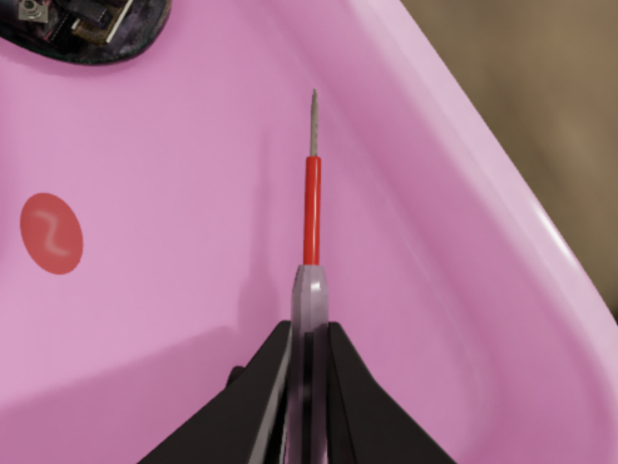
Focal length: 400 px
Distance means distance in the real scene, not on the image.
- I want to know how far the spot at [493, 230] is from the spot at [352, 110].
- 2.4 in.
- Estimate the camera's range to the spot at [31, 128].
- 5.7 in.
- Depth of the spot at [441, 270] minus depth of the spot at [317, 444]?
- 1.0 in.
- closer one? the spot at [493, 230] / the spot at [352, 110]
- The spot at [493, 230].
